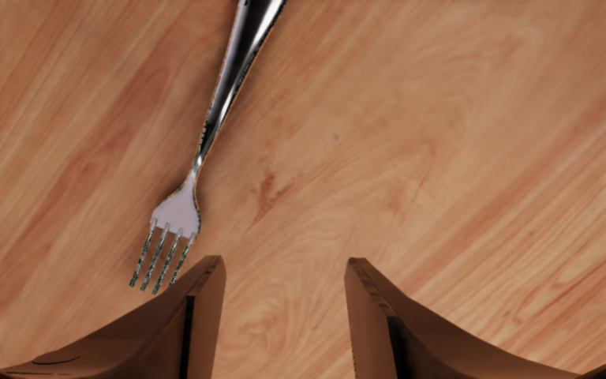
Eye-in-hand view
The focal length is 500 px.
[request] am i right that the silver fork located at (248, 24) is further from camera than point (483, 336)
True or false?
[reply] False
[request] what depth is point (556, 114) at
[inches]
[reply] Around 7.8 in.
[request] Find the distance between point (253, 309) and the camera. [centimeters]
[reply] The depth is 22.8 cm.
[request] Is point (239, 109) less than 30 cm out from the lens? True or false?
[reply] True
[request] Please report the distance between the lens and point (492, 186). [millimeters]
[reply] I'd estimate 210 mm.
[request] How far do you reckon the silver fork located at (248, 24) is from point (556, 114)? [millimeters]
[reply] ~127 mm
